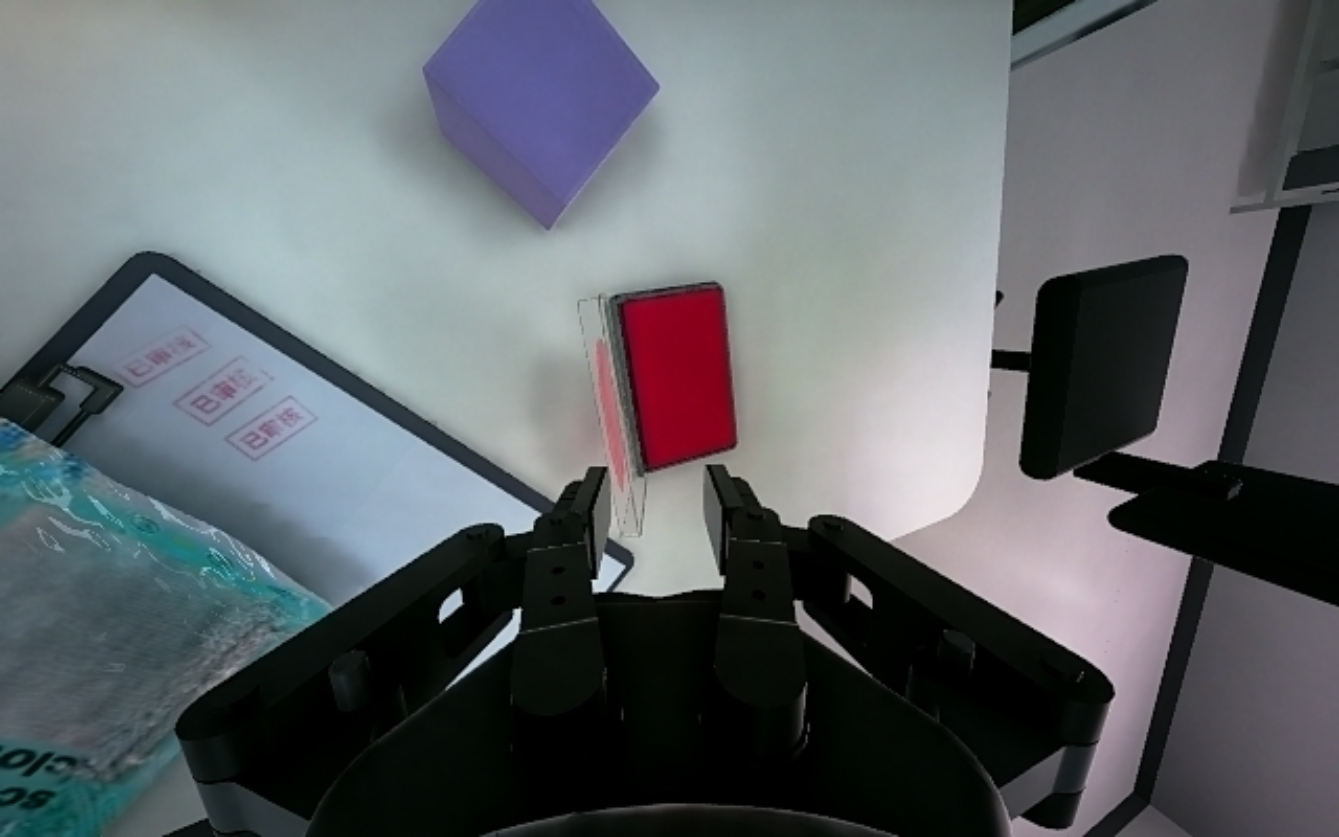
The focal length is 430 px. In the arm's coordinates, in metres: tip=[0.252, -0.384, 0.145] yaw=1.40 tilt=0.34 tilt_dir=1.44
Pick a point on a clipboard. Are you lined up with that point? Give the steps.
Clipboard: at (15, 400)
Going straight down, the gripper lands at: (612, 446)
Error right in the image ≈ -0.237 m
Error up in the image ≈ 0.030 m
Image right, in the arm's axes = (cos(yaw), sin(yaw)) = (cos(1.40), sin(1.40)) = (0.170, 0.985)
Image up, in the arm's axes = (-sin(yaw), cos(yaw)) = (-0.985, 0.170)
Move = error right * image right + error up * image up = -0.237 * (0.170, 0.985) + 0.030 * (-0.985, 0.170) = (-0.070, -0.228) m
Goal = tip + move = (0.252, -0.384) + (-0.070, -0.228) = (0.182, -0.612) m
Distance to move = sqrt((-0.070)^2 + (-0.228)^2) = 0.239 m
Lined up (within 0.02 m)? 0.239 >= 0.02, so no
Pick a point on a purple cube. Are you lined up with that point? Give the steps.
Purple cube: at (572, 103)
Going straight down, the gripper lands at: (612, 446)
Error right in the image ≈ -0.008 m
Error up in the image ≈ 0.149 m
Image right, in the arm's axes = (cos(yaw), sin(yaw)) = (cos(1.40), sin(1.40)) = (0.170, 0.985)
Image up, in the arm's axes = (-sin(yaw), cos(yaw)) = (-0.985, 0.170)
Move = error right * image right + error up * image up = -0.008 * (0.170, 0.985) + 0.149 * (-0.985, 0.170) = (-0.148, 0.017) m
Goal = tip + move = (0.252, -0.384) + (-0.148, 0.017) = (0.104, -0.367) m
Distance to move = sqrt((-0.148)^2 + 0.017^2) = 0.149 m
Lined up (within 0.02 m)? 0.149 >= 0.02, so no
